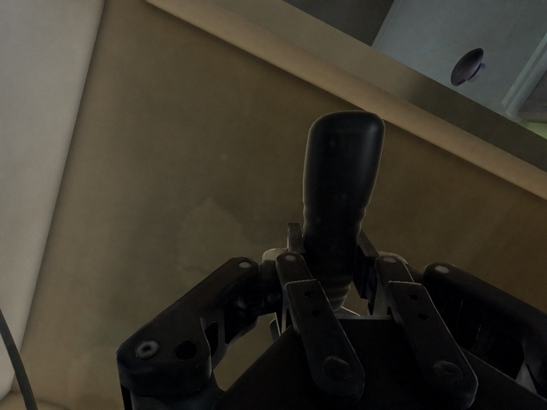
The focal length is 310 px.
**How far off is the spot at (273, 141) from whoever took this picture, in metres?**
0.204 m

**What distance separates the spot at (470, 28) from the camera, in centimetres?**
32.3 cm

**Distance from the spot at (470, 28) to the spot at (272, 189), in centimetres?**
29.3 cm

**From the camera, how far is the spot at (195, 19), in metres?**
0.157 m

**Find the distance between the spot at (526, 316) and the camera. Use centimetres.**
9.5 cm

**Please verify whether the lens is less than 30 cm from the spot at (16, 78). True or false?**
true

